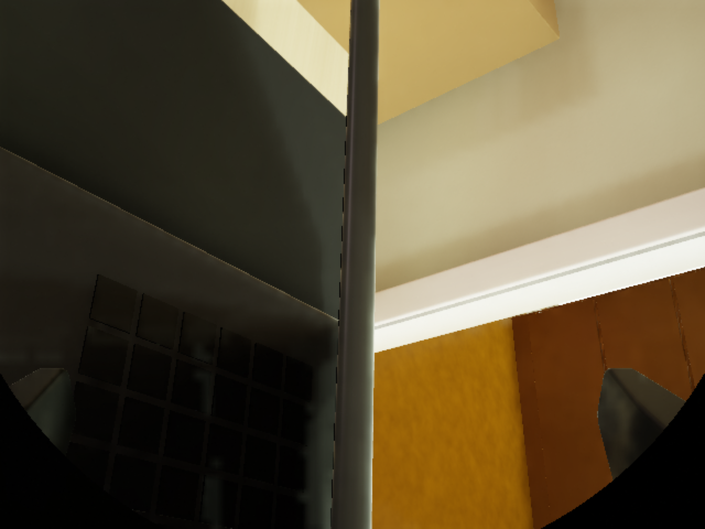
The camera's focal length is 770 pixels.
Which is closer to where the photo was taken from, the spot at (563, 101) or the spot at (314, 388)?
The spot at (314, 388).
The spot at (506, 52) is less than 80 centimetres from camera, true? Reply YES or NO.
NO.
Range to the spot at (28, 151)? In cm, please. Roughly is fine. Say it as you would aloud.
Twenty-seven centimetres.
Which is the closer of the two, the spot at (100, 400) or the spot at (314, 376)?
The spot at (100, 400).
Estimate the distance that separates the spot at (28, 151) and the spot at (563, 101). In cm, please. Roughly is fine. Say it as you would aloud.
One hundred sixteen centimetres.
